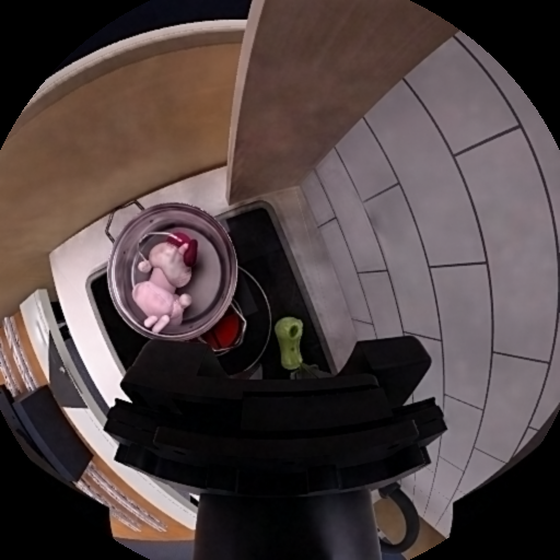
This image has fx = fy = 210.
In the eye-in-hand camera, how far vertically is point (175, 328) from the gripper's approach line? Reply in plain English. Relative to where the jaws point in the wrist view, point (175, 328) is 32 millimetres up.
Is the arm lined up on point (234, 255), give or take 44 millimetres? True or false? false
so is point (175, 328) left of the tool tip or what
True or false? true
